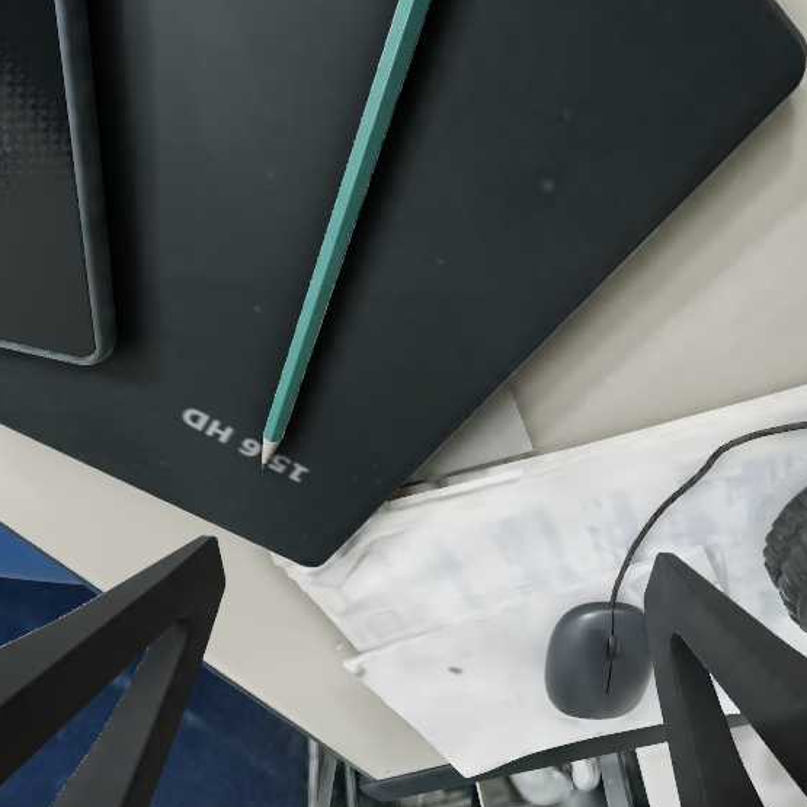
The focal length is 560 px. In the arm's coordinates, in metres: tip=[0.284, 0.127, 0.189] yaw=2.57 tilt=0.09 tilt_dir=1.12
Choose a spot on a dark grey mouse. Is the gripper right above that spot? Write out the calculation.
Dark grey mouse: pixel (592, 679)
Where the gripper would land: (451, 344)
Error right in the image ~ 0.080 m
Error up in the image ~ -0.178 m
Image right, in the arm's axes = (cos(yaw), sin(yaw)) = (cos(2.57), sin(2.57)) = (-0.841, 0.541)
Image up, in the arm's axes = (-sin(yaw), cos(yaw)) = (-0.541, -0.841)
Move = error right * image right + error up * image up = 0.080 * (-0.841, 0.541) + (-0.178) * (-0.541, -0.841) = (0.029, 0.193) m
Target = tip + move = (0.284, 0.127) + (0.029, 0.193) = (0.313, 0.320) m
Distance to move = sqrt(0.029**2 + 0.193**2) = 0.195 m
Lined up (within 0.02 m)? 0.195 >= 0.02, so no
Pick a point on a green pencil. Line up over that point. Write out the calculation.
Green pencil: pixel (304, 342)
Where the gripper would land: (451, 344)
Error right in the image ~ -0.047 m
Error up in the image ~ 0.002 m
Image right, in the arm's axes = (cos(yaw), sin(yaw)) = (cos(2.57), sin(2.57)) = (-0.841, 0.541)
Image up, in the arm's axes = (-sin(yaw), cos(yaw)) = (-0.541, -0.841)
Move = error right * image right + error up * image up = -0.047 * (-0.841, 0.541) + 0.002 * (-0.541, -0.841) = (0.038, -0.027) m
Target = tip + move = (0.284, 0.127) + (0.038, -0.027) = (0.322, 0.100) m
Distance to move = sqrt(0.038**2 + (-0.027)**2) = 0.047 m
Lined up already (within 0.02 m)? 0.047 >= 0.02, so no
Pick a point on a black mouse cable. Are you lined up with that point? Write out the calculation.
Black mouse cable: pixel (655, 516)
Where the gripper would land: (451, 344)
Error right in the image ~ 0.095 m
Error up in the image ~ -0.088 m
Image right, in the arm's axes = (cos(yaw), sin(yaw)) = (cos(2.57), sin(2.57)) = (-0.841, 0.541)
Image up, in the arm's axes = (-sin(yaw), cos(yaw)) = (-0.541, -0.841)
Move = error right * image right + error up * image up = 0.095 * (-0.841, 0.541) + (-0.088) * (-0.541, -0.841) = (-0.032, 0.125) m
Target = tip + move = (0.284, 0.127) + (-0.032, 0.125) = (0.252, 0.252) m
Distance to move = sqrt((-0.032)**2 + 0.125**2) = 0.129 m
Lined up (within 0.02 m)? 0.129 >= 0.02, so no
